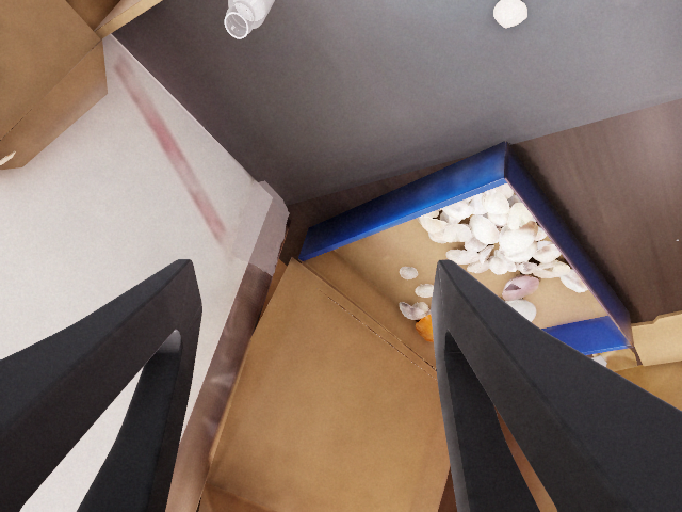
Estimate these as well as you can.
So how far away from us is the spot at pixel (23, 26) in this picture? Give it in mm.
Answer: 289
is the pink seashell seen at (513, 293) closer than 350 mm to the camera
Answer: No.
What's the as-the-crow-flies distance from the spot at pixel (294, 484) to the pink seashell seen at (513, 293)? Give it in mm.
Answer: 277
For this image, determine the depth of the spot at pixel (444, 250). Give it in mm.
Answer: 494
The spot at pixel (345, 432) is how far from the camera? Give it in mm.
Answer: 494
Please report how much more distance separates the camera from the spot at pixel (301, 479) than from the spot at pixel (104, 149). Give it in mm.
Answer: 112
